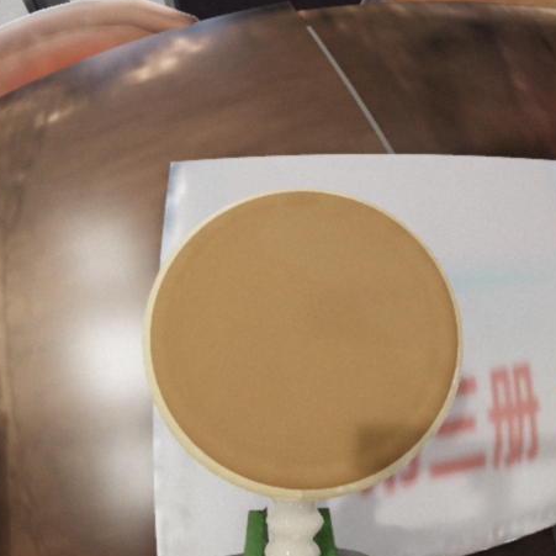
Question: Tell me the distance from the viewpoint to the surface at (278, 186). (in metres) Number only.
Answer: 0.227

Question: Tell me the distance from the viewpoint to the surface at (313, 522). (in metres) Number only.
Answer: 0.098

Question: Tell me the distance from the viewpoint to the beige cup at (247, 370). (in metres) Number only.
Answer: 0.100

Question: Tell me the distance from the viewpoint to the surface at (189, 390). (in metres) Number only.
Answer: 0.098

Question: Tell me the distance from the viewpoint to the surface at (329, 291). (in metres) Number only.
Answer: 0.108

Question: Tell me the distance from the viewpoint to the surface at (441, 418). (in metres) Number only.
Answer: 0.097

